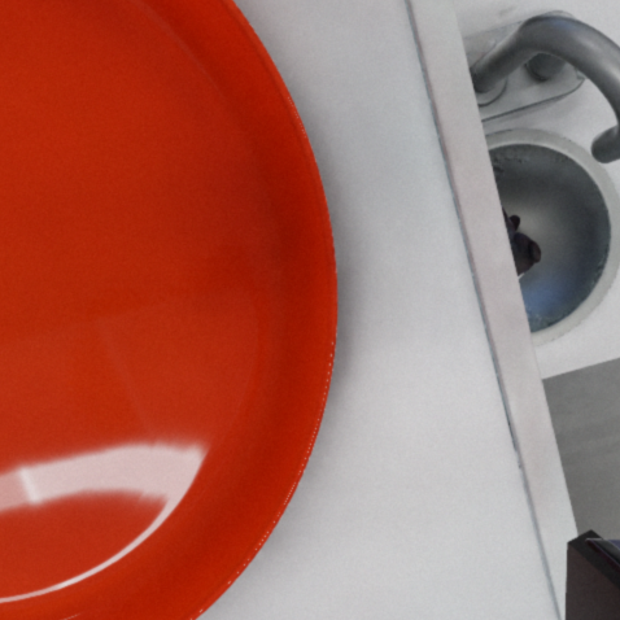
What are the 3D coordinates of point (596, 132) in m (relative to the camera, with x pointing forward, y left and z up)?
(0.532, -0.209, 0.129)

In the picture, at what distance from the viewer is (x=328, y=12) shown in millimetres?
150

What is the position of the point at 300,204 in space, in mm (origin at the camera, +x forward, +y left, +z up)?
(142, 2, 21)

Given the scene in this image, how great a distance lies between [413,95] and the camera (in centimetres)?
15.3

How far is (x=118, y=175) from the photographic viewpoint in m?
0.148

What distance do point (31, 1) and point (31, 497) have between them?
0.109 m

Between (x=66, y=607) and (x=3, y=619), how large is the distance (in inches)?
0.64

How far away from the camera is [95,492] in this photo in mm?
155

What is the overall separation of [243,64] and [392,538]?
0.112 m

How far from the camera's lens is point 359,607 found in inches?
6.49

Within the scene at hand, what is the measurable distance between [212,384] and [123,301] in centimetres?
2.7

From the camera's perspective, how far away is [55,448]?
0.502 feet

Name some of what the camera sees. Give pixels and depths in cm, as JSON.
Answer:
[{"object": "toy faucet", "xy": [576, 39], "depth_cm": 37.2}]

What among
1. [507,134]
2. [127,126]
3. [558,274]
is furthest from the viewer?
[558,274]

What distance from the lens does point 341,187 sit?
0.154 m

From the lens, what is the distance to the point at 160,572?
0.155 metres

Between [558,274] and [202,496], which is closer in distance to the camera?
[202,496]
